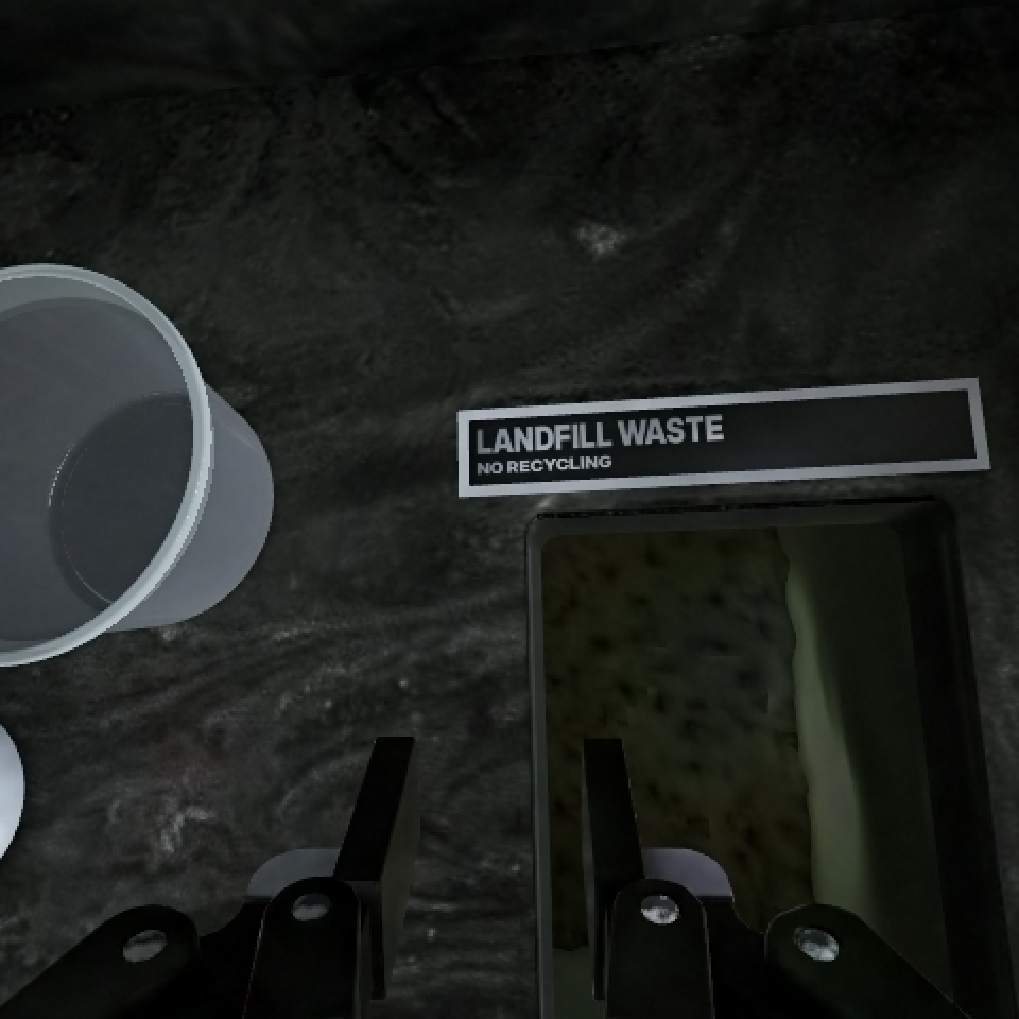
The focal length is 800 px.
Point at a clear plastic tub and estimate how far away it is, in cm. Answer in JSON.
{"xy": [37, 525], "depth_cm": 29.8}
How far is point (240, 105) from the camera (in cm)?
33.0
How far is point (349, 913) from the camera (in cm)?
10.0
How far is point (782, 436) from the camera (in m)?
0.279
